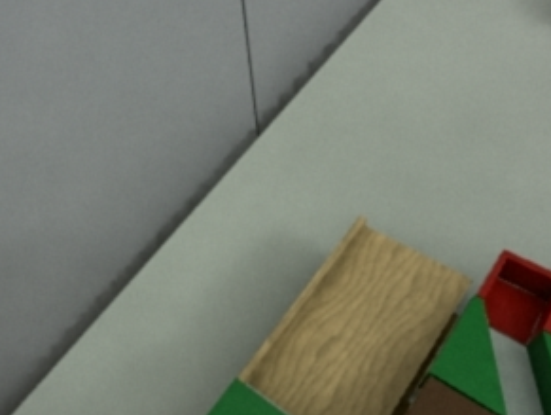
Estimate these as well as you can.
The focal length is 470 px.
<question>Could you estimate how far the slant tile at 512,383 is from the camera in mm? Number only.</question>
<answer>197</answer>
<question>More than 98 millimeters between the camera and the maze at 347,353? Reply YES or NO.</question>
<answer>YES</answer>
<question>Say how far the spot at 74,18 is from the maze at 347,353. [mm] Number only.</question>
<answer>189</answer>
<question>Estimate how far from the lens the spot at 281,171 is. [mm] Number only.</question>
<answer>326</answer>
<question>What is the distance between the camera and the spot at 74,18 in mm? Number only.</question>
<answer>205</answer>
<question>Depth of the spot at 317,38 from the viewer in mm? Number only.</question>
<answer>414</answer>
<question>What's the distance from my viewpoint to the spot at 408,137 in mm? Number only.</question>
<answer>337</answer>
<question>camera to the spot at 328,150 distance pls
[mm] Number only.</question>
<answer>334</answer>
